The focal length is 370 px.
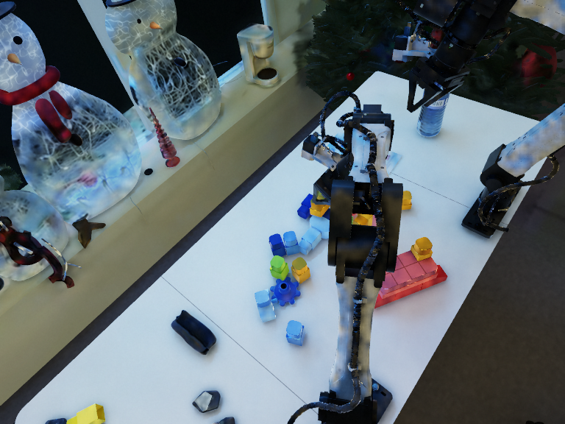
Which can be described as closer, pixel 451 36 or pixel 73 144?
pixel 451 36

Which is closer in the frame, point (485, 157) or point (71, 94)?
point (485, 157)

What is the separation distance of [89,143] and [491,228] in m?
1.33

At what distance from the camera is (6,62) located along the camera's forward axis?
110.3 cm

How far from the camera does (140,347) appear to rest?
807 millimetres

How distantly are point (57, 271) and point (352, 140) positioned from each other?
1254 mm

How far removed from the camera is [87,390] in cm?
76.6

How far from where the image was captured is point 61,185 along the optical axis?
141.0 cm

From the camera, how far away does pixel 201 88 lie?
5.509ft

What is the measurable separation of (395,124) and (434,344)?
660 millimetres

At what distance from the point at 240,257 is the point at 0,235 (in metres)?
0.89

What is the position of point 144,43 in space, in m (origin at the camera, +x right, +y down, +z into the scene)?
(-0.531, -0.647, 1.422)

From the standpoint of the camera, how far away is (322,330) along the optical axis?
779 millimetres

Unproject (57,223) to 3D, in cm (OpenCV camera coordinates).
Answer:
(-86.9, 4.4, 142.9)

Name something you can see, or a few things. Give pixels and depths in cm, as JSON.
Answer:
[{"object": "white coffee maker", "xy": [255, 65], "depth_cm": 195.4}]

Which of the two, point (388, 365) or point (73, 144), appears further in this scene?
point (73, 144)

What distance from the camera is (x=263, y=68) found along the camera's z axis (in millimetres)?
2019

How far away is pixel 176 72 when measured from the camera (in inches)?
61.82
